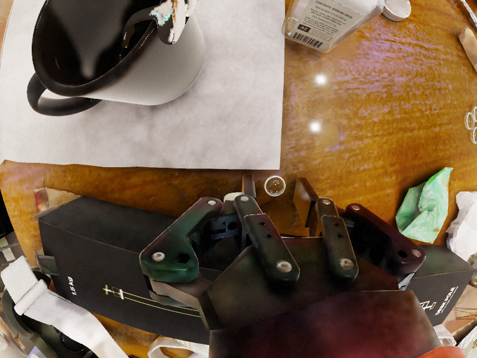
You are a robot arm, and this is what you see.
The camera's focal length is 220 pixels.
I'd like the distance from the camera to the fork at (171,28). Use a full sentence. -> The fork at (171,28) has a depth from the camera of 5.2 centimeters.
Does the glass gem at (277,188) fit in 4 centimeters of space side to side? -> yes
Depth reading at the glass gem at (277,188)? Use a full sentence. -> In camera coordinates, the glass gem at (277,188) has a depth of 17.6 centimeters.
